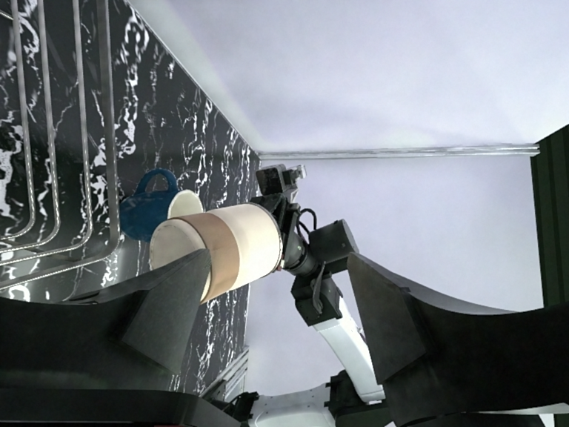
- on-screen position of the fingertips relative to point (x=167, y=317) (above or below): above
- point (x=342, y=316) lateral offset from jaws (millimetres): 98 to the right
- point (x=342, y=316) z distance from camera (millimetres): 394
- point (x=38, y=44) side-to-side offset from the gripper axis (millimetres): 259 to the left
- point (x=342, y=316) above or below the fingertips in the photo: below
